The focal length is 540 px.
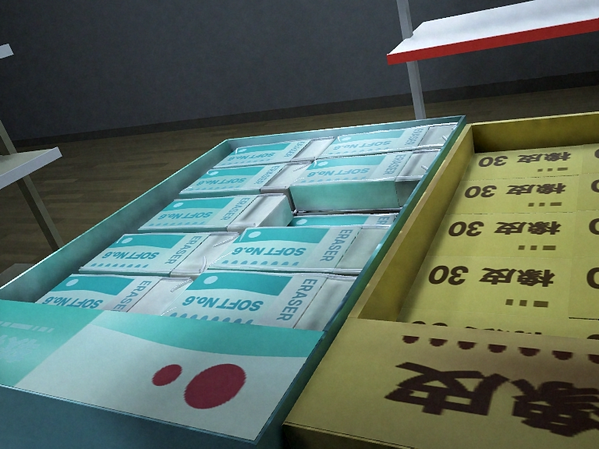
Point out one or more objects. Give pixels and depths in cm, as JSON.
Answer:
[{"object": "packed yellow eraser", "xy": [466, 234], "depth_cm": 15.8}]

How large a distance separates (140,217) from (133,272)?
5.0 cm

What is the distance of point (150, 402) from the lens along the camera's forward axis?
0.322 feet

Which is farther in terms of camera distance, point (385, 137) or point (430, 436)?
point (385, 137)

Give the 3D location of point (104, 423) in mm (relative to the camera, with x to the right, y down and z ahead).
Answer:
(-37, 38, 103)

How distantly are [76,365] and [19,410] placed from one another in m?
0.018

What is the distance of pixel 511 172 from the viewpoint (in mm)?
185

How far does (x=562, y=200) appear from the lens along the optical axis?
0.160 m

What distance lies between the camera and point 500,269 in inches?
5.45

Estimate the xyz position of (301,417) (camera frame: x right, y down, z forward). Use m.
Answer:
(0.000, 0.032, 0.089)

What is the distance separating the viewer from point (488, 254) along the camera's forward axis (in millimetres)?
145

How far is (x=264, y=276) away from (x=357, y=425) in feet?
0.209

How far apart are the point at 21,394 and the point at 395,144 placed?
14.9 centimetres

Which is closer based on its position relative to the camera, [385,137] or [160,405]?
[160,405]

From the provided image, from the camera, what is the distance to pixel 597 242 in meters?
0.138

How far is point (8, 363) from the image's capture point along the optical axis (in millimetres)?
123

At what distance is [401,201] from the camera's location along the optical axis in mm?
180

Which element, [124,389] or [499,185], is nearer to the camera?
[124,389]
